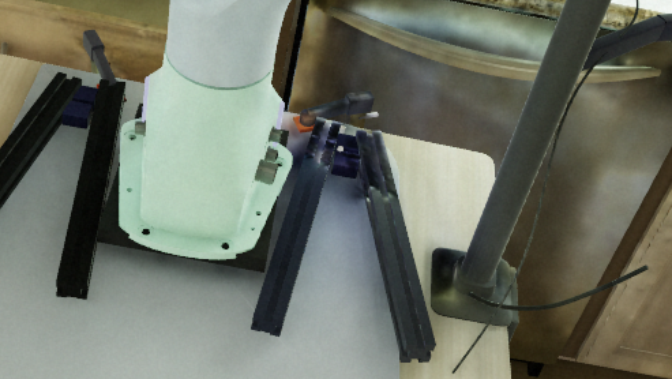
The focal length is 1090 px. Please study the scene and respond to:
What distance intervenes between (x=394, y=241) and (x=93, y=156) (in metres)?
0.341

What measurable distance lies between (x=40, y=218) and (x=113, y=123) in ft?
0.484

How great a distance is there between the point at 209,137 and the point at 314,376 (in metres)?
0.256

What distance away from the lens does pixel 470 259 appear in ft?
3.739

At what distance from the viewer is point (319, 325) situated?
43.48 inches

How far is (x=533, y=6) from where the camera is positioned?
146.9 centimetres

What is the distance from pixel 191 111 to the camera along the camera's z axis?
3.524 ft

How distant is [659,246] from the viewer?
1.811 m

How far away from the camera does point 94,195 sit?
1138 millimetres

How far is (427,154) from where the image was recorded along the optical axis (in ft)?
4.335

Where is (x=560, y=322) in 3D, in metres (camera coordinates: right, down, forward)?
(0.401, 0.237, 1.963)

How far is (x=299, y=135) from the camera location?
4.255 ft

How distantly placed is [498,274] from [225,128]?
34.3 cm

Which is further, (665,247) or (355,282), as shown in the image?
(665,247)

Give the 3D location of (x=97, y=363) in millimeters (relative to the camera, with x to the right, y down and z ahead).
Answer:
(-226, 165, 1025)

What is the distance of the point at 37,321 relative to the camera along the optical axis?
3.432 feet

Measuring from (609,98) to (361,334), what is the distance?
67.7cm

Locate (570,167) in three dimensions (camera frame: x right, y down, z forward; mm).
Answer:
(362, -35, 1697)

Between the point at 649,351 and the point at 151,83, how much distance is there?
124.5cm
